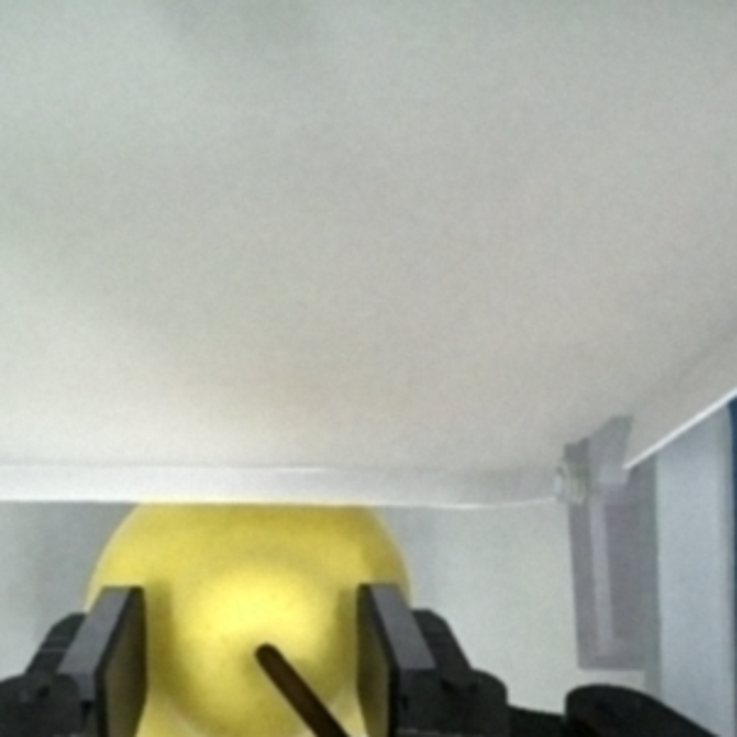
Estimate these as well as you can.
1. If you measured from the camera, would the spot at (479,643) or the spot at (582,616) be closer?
The spot at (582,616).
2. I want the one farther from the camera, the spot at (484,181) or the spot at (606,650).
The spot at (606,650).
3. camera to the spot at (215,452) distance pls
13.5 cm.
